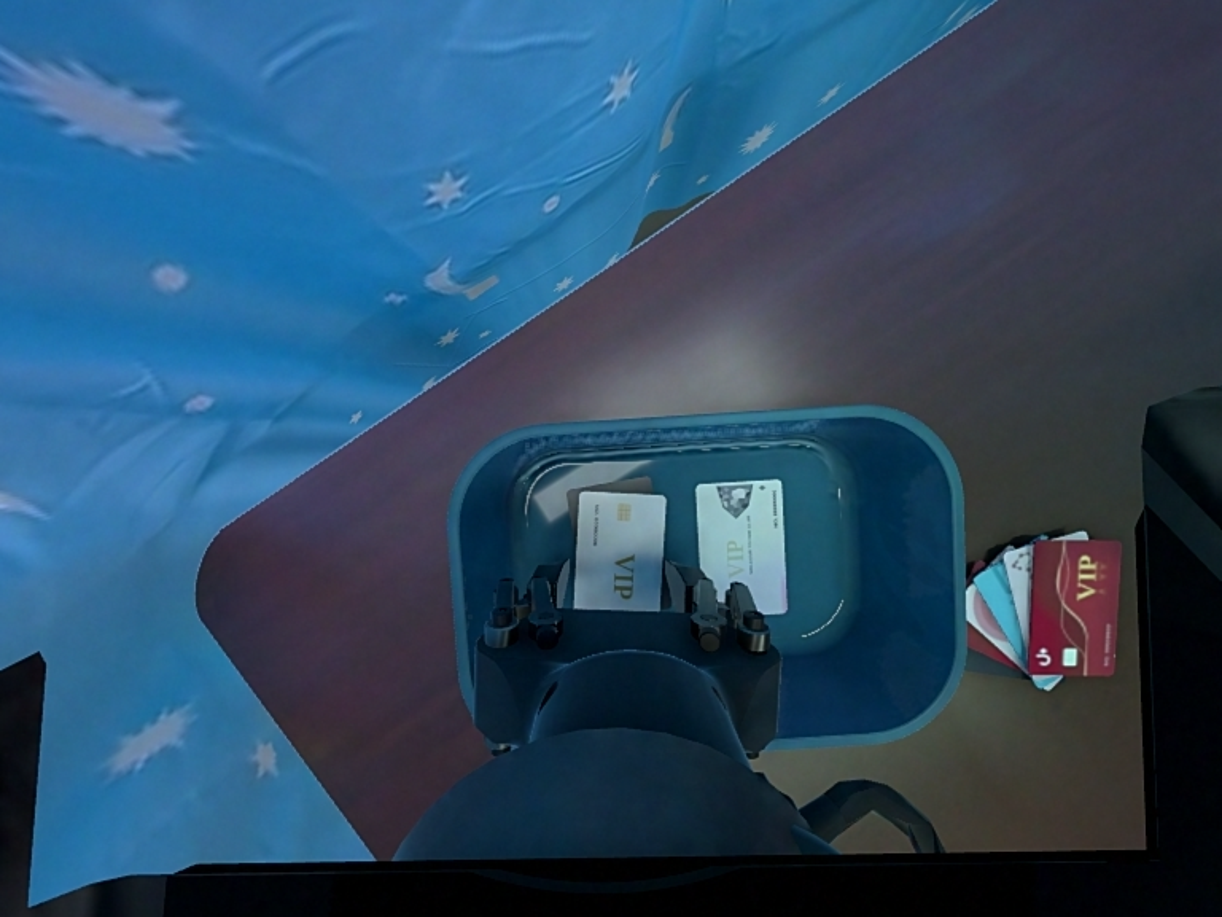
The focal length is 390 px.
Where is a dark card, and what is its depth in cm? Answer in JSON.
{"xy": [573, 497], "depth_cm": 24.3}
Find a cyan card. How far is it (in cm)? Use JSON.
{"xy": [1000, 594], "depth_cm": 24.6}
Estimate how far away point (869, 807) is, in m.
0.074
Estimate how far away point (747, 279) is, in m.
0.248
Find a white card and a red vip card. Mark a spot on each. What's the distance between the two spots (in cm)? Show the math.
White card: at (627, 532), depth ≈ 24.2 cm
Red vip card: at (1078, 567), depth ≈ 24.1 cm
Gap in the image plane ≈ 28.0 cm
Depth gap = 24.2 - 24.1 = 0.1 cm
Straight-line distance = √(gap in the image plane² + depth gap²) = √(28.0² + 0.1²) = 28.0 cm
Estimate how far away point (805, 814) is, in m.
0.072
